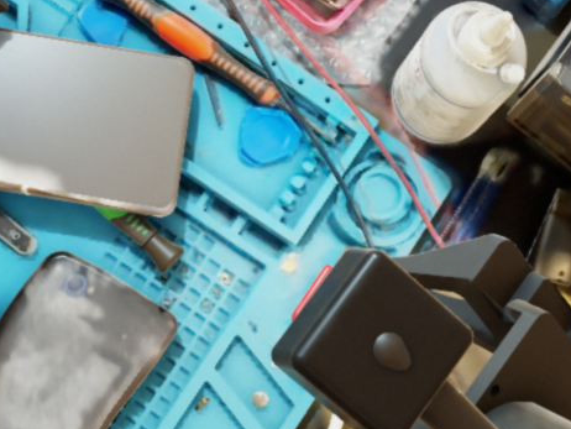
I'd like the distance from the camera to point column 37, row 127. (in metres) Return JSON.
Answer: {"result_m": 0.756}
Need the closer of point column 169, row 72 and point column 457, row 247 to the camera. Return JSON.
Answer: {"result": "point column 457, row 247"}
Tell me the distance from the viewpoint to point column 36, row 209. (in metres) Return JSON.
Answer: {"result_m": 0.770}
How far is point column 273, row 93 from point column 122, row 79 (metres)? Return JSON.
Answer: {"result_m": 0.070}
